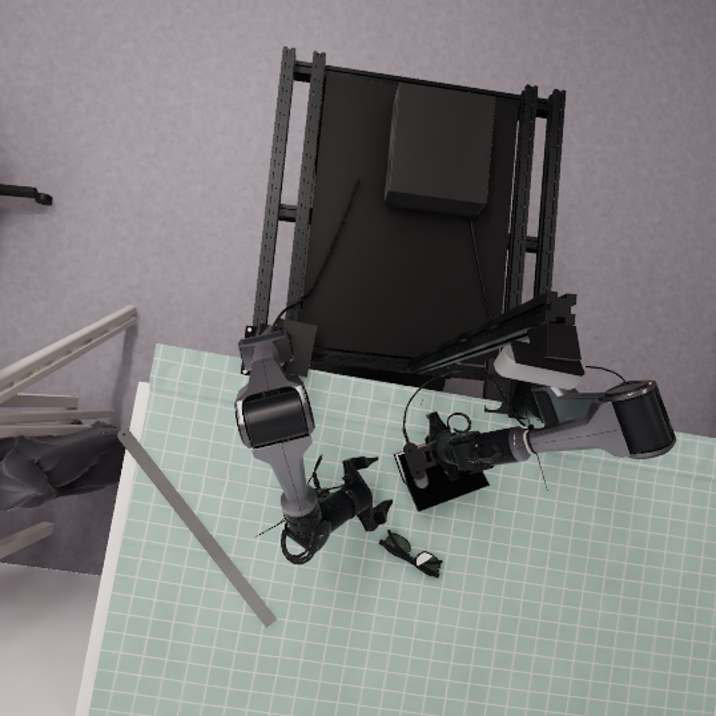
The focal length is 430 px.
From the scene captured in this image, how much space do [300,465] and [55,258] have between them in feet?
5.347

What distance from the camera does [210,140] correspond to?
1800 mm

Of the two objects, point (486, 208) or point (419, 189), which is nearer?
point (419, 189)

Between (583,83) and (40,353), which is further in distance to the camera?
(583,83)

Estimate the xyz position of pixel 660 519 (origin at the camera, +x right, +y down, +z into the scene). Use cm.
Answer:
(71.7, 39.0, 102.6)

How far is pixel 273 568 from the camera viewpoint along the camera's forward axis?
0.920m

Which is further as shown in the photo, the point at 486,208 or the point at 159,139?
the point at 159,139

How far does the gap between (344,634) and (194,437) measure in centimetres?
54.7

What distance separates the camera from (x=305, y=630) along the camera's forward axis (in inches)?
35.87

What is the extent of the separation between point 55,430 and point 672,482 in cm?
163.8

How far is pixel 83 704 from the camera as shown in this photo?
0.847m

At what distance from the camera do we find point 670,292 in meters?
1.932

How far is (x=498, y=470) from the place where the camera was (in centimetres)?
99.9

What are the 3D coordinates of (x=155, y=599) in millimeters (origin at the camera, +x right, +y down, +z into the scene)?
(-438, 524, 887)

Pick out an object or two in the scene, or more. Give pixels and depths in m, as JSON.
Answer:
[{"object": "bag", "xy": [29, 469], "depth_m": 0.993}, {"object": "black glasses", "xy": [421, 560], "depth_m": 0.933}, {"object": "ruler", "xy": [160, 485], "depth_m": 0.915}, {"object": "box", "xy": [443, 127], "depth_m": 1.049}]

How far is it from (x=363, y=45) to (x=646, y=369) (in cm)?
180.3

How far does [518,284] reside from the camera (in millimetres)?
1075

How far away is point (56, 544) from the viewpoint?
1.551m
